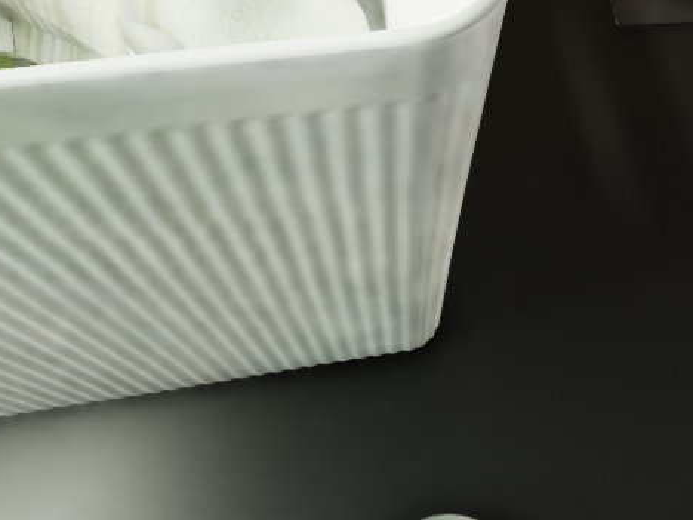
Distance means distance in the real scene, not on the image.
d(the spot at pixel column 689, row 116, the spot at pixel column 674, row 71): 3 centimeters
d(the spot at pixel column 640, row 314, the spot at pixel column 470, row 377): 8 centimeters
d(the spot at pixel column 437, row 114, the spot at pixel column 171, row 220): 6 centimeters
deeper object, the spot at pixel column 561, row 394 vs the spot at pixel column 171, row 220: The spot at pixel column 561, row 394
